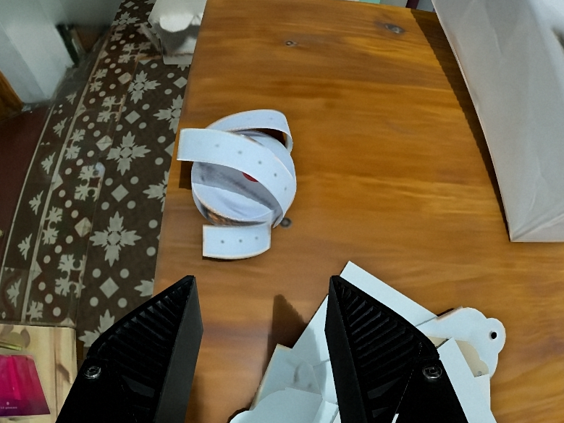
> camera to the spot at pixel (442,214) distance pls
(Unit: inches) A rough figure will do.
around 10 in
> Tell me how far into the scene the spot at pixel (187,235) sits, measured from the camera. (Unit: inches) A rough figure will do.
around 9 in
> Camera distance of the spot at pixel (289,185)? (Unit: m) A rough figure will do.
around 0.21 m
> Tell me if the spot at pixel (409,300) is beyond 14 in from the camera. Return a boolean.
false
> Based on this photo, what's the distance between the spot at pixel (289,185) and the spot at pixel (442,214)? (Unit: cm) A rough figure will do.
around 12 cm
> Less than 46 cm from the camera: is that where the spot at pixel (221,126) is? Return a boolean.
true
